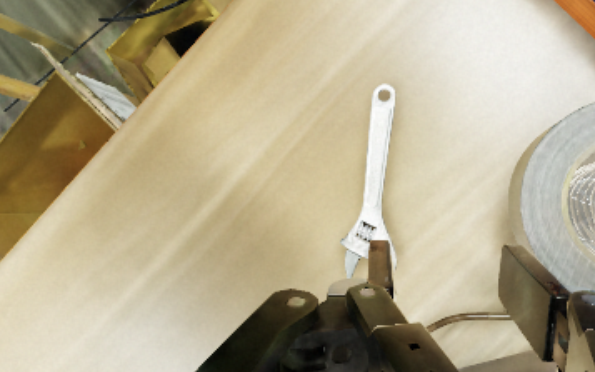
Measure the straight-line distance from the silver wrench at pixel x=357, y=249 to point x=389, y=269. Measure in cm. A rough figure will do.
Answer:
Around 19cm.
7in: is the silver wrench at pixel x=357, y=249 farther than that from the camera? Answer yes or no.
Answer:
Yes.
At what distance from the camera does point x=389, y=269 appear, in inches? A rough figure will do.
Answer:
Around 5in.
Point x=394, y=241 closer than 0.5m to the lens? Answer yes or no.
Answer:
Yes.
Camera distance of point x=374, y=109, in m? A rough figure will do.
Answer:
Around 0.32m.
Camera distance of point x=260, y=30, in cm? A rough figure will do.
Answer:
Around 36cm.
